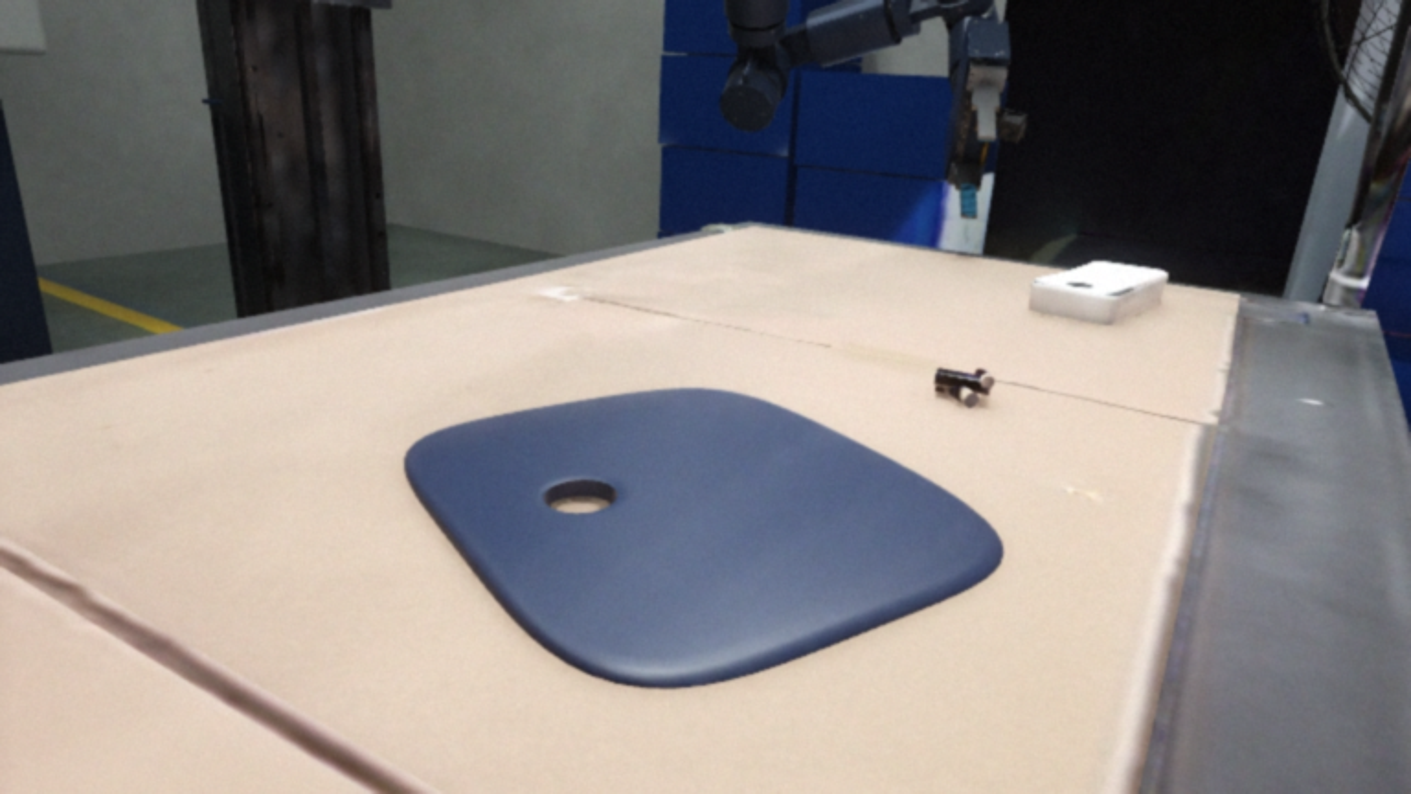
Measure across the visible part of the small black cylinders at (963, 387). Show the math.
Actual span ≈ 3.5 cm
Opposite edges: (935, 387), (991, 387)
Apparent span = 991 - 935 = 56 px
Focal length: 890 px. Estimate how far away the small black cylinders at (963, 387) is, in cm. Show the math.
Depth = focal length * actual span / apparent span = 890 * 3.5 / 56 = 55.6 cm
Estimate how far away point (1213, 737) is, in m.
0.264
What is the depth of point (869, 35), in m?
1.135
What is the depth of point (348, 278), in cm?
96.8
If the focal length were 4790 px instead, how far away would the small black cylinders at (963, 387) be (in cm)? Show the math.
Depth = focal length * actual span / apparent span = 4790 * 3.5 / 56 = 299.4 cm
